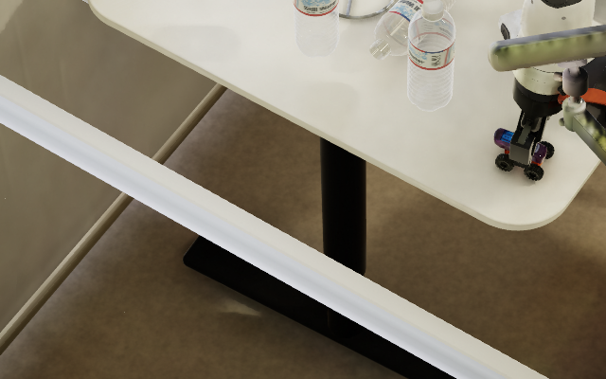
| the standing water bottle located at (423, 54) distance from viewpoint (feet) | 9.0 |
| viewer distance to the metal paper towel holder located at (372, 15) (feet) | 9.7 |
| distance from the spot at pixel (581, 212) to the spot at pixel (9, 353) (feet) | 3.4 |
| range to the spot at pixel (487, 86) (feet) | 9.5 |
| the spot at pixel (581, 212) distance from lens (feet) | 12.0 |
| the spot at pixel (9, 353) depth (from camera) (feet) | 11.6 |
| the spot at pixel (545, 361) observed depth (feet) | 11.4 |
